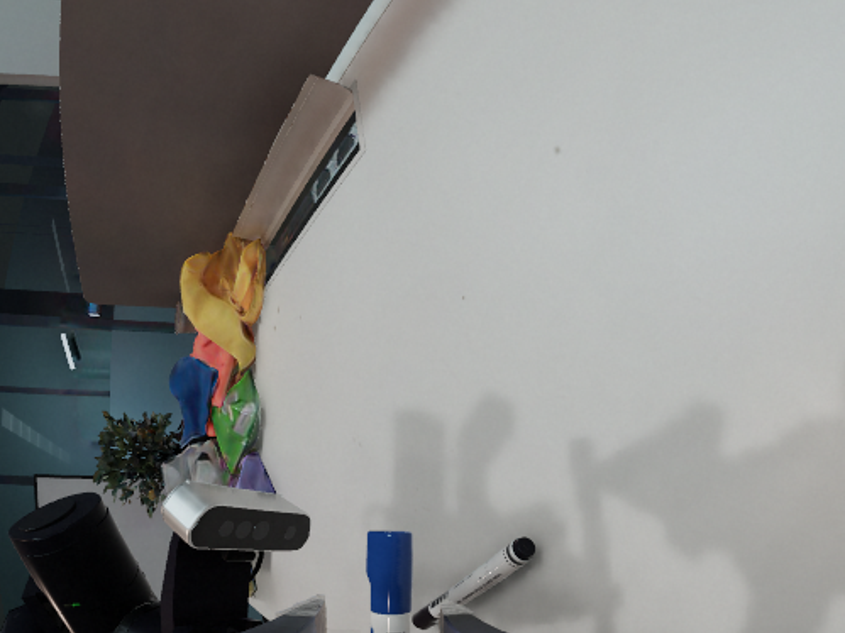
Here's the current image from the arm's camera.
Question: What is the forward (approach-axis) distance from the jaw tips to pixel (425, 413)?
A. 20 centimeters
B. 38 centimeters
Answer: A

Question: For alignment with pixel (425, 413), is a rightward move of the end effector required?
A. No
B. Yes
Answer: B

Question: remaining end effector advance to pixel (574, 540)?
A. 2 centimeters
B. 5 centimeters
C. 3 centimeters
D. 8 centimeters
Answer: D

Question: How far is pixel (574, 540) laterally from where the fingertips are?
A. right 10 centimeters
B. left 10 centimeters
Answer: A

